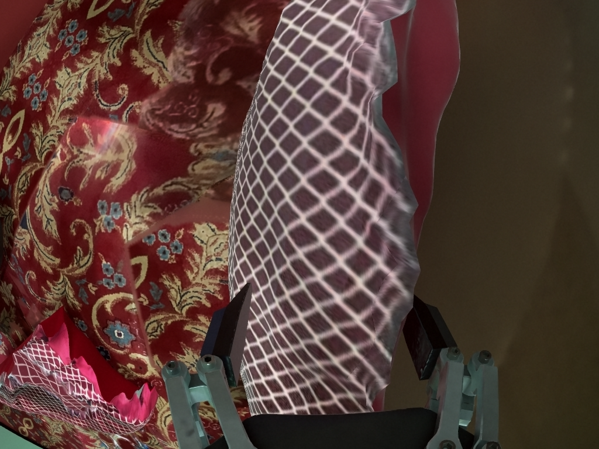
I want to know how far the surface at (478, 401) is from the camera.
about 78 mm
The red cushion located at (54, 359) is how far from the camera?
about 440 mm
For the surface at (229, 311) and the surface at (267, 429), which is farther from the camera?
the surface at (229, 311)
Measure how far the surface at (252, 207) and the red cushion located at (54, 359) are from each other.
about 589 mm
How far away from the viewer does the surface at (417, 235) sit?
about 138 mm
